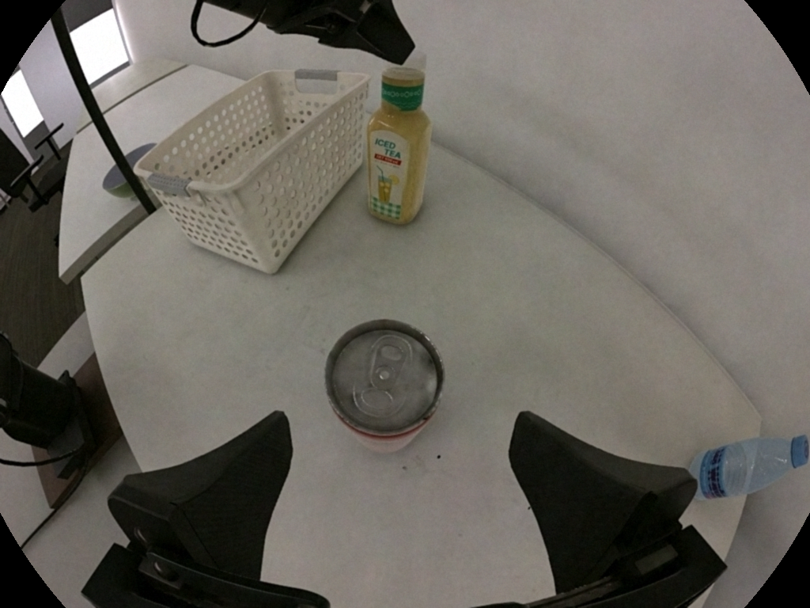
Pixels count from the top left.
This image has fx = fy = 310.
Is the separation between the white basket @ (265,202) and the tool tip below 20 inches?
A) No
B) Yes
B
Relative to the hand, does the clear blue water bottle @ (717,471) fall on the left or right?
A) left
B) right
B
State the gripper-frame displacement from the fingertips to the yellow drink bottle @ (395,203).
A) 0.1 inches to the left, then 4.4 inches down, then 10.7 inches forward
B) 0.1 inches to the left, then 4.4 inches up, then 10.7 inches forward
B
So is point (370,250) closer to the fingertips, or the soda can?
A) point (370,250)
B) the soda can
B
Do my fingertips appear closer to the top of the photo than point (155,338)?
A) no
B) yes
A
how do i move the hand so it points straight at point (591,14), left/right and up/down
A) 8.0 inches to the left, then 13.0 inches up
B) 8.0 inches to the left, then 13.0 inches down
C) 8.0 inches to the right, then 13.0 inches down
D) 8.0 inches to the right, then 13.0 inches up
D
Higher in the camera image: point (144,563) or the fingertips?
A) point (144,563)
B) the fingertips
B
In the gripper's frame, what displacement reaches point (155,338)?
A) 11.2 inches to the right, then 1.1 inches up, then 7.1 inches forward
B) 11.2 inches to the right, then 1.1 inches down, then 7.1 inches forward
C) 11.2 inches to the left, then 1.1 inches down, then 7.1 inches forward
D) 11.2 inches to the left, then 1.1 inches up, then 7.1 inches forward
C
